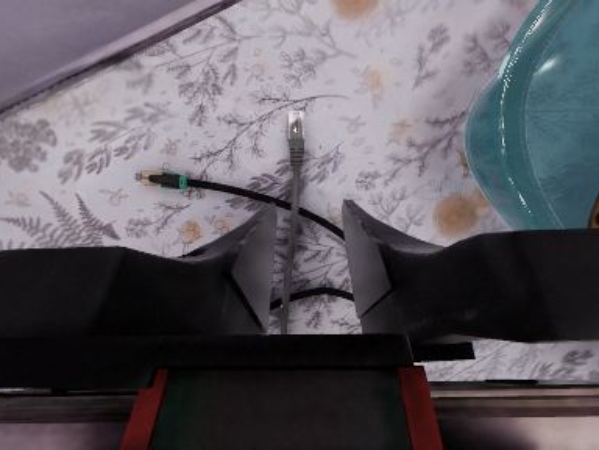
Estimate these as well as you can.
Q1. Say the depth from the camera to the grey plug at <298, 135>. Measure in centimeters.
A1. roughly 19.3 centimeters

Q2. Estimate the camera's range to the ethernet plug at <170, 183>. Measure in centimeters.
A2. roughly 19.4 centimeters

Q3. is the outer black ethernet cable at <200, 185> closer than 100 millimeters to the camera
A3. no

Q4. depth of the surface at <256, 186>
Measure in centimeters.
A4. roughly 20.6 centimeters

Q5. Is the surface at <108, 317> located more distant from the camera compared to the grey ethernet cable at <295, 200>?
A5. no

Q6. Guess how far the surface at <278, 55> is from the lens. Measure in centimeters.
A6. roughly 19.5 centimeters

